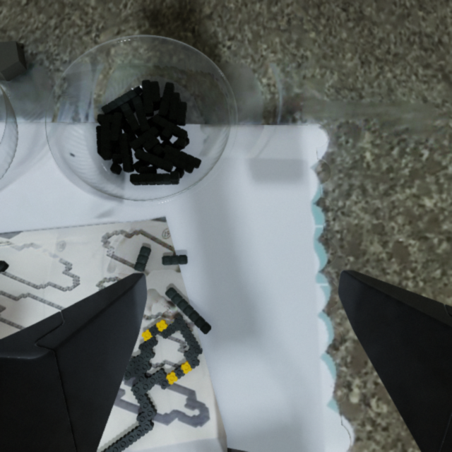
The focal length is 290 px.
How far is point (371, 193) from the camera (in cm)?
30.5
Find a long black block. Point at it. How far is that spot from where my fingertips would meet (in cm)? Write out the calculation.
Where the fingertips would meet: pixel (243, 285), depth ≈ 10.9 cm
Long black block: pixel (152, 131), depth ≈ 28.7 cm
Forward = object depth - fingertip depth = 28.7 - 10.9 = 17.8 cm
Right of the fingertips ≈ -7.8 cm
Down from the fingertips ≈ -11.5 cm
Total distance = √(forward² + right² + down²) = √(17.8² + (-7.8)² + (-11.5)²) = 22.6 cm
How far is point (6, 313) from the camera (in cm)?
26.0
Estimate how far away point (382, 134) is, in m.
0.320
